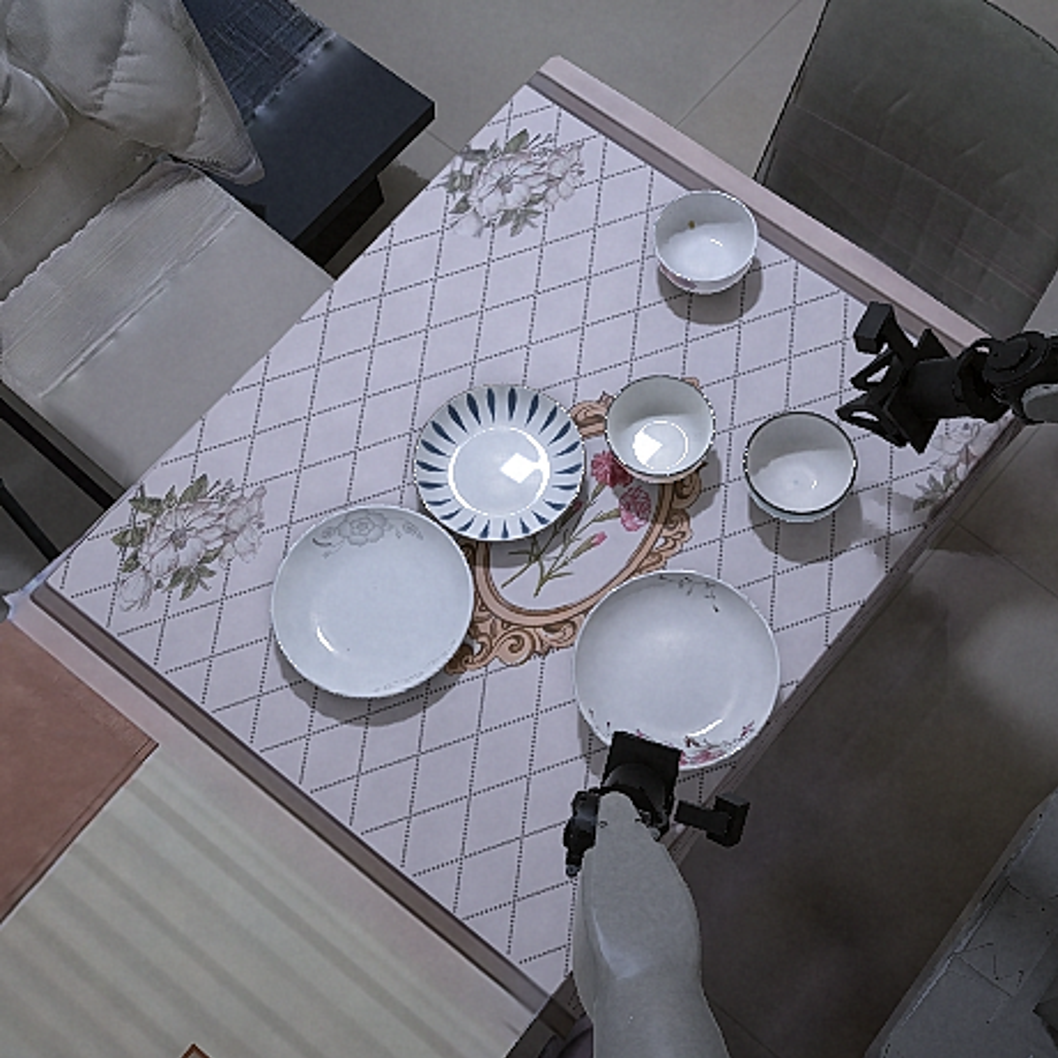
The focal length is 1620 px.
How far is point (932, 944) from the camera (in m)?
2.290
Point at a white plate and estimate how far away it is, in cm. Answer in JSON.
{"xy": [647, 647], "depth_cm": 164.0}
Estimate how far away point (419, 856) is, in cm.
161.1
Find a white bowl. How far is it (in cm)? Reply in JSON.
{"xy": [714, 221], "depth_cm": 182.0}
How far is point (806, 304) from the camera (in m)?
1.799
